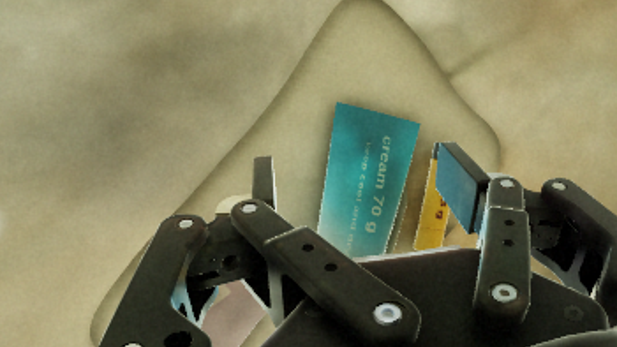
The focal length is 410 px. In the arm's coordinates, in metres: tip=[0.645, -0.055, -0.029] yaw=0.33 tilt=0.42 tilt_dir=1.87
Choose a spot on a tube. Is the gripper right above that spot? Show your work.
Tube: pixel (374, 148)
Going straight down, the gripper lands at: (339, 161)
Error right in the picture ≈ 0.020 m
Error up in the picture ≈ 0.005 m
Picture right, in the arm's axes = (cos(yaw), sin(yaw)) = (cos(0.33), sin(0.33)) = (0.946, 0.324)
Picture up, in the arm's axes = (-sin(yaw), cos(yaw)) = (-0.324, 0.946)
Move = error right × picture right + error up × picture up = 0.020 × (0.946, 0.324) + 0.005 × (-0.324, 0.946) = (0.017, 0.011) m
Goal = tip + move = (0.645, -0.055) + (0.017, 0.011) = (0.662, -0.044) m
Length of the move = √(0.017² + 0.011²) = 0.02025 m
Lined up (within 0.02 m)? 0.02025 ≥ 0.02, so no
